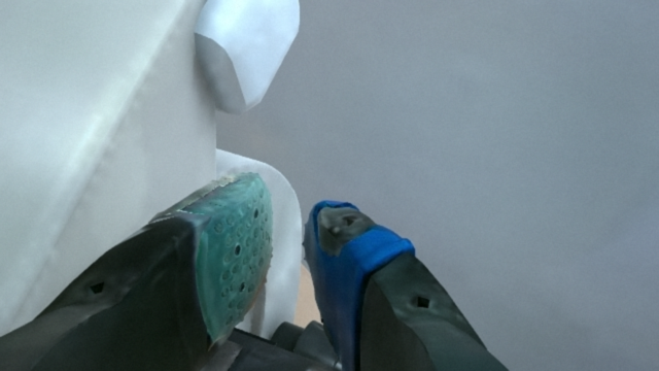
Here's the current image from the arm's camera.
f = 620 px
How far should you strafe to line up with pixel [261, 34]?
left: 0.4 inches
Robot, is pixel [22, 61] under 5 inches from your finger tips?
yes
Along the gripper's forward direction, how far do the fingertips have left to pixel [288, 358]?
3.3 inches
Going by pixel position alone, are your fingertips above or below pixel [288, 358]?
above
